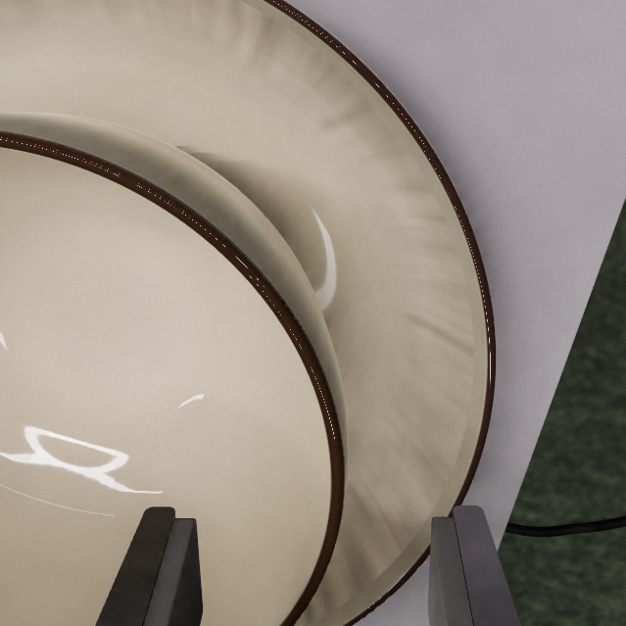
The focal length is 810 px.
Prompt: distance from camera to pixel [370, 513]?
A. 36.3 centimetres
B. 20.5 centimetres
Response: B

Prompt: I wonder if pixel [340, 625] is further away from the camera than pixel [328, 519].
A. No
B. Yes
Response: B

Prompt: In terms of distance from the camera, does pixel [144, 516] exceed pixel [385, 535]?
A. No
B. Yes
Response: A

